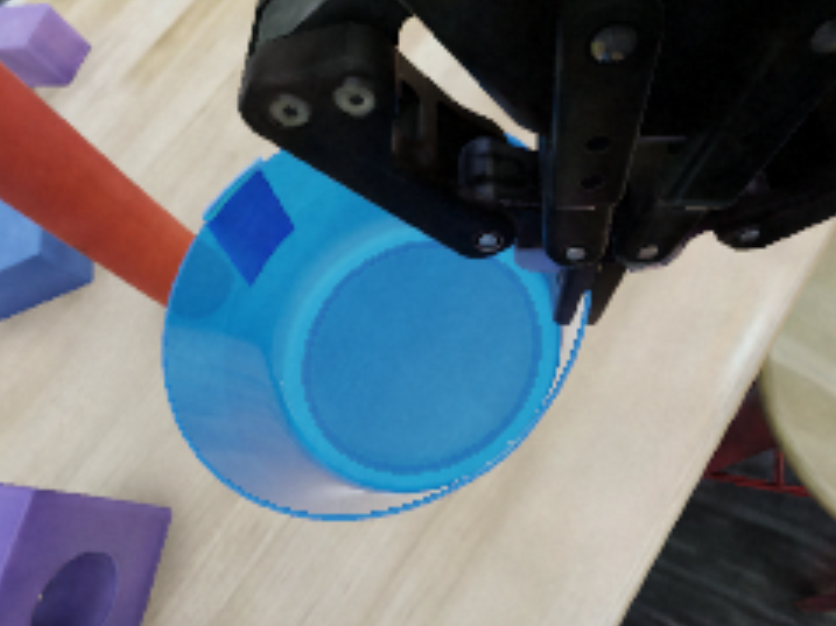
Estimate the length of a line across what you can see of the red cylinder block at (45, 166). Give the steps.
Actual size ≈ 3.6 cm
Edges: (17, 209), (72, 126)
Size in pixels = √((72 − 17)² + (209 − 126)²) = 100 px
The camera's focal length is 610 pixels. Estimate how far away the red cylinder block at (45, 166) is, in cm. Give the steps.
Depth = focal length × actual size / size in pixels = 610 × 3.6 / 100 = 22.0 cm
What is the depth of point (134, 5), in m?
0.445
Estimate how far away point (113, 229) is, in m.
0.246
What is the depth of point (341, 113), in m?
0.086
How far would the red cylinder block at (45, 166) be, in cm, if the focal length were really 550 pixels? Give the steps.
Depth = focal length × actual size / size in pixels = 550 × 3.6 / 100 = 19.8 cm
